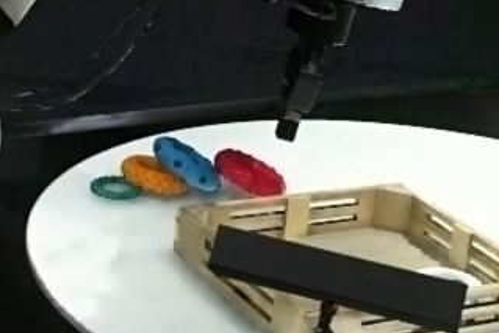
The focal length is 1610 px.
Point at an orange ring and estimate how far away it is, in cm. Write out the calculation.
Pixel: (150, 172)
Endpoints: (128, 157), (174, 193)
Apparent size = sqrt((174 - 128)**2 + (193 - 157)**2) = 58 px
Physical size ~ 7.3 cm
Depth = focal length * physical size / apparent size = 1610 * 7.3 / 58 = 202.6 cm
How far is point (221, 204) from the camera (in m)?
1.80
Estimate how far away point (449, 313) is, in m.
1.07
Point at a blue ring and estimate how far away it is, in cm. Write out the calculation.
Pixel: (166, 149)
Endpoints: (154, 140), (219, 186)
Apparent size = sqrt((219 - 154)**2 + (186 - 140)**2) = 80 px
Physical size ~ 9.6 cm
Depth = focal length * physical size / apparent size = 1610 * 9.6 / 80 = 193.2 cm
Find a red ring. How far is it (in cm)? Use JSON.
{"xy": [243, 177], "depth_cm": 193.4}
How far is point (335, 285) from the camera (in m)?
1.09
